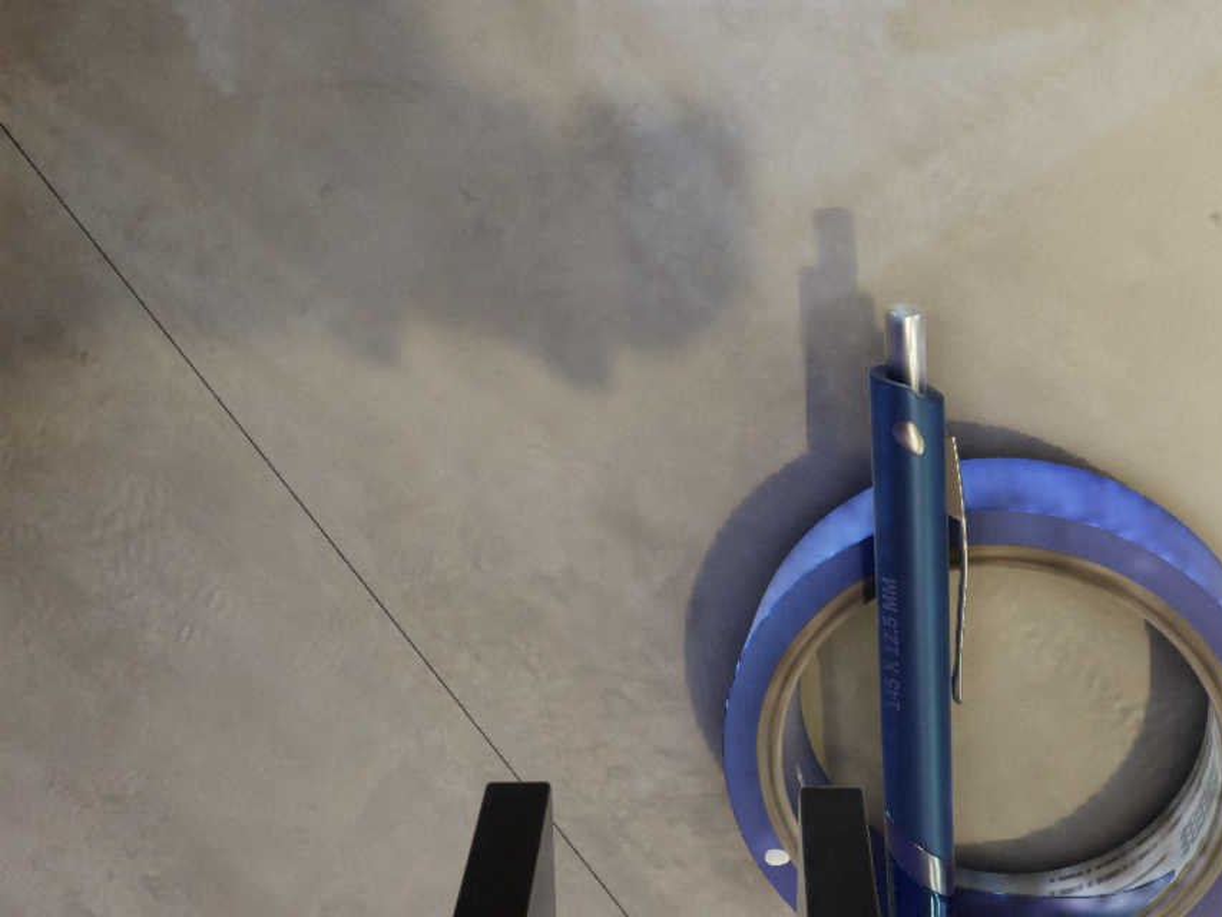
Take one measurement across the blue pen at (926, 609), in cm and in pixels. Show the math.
True span ≈ 1.4 cm
Edge pixels: (876, 611), (965, 608)
Apparent span = √((965 − 876)² + (611 − 608)²) = 89 px
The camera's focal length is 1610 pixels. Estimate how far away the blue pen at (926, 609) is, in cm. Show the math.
Depth = focal length × true span / apparent span = 1610 × 1.4 / 89 = 25.3 cm
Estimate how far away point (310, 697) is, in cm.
32.4
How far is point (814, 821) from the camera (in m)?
0.170
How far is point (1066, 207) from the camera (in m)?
0.265
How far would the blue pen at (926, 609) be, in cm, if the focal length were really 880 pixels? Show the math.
Depth = focal length × true span / apparent span = 880 × 1.4 / 89 = 13.8 cm
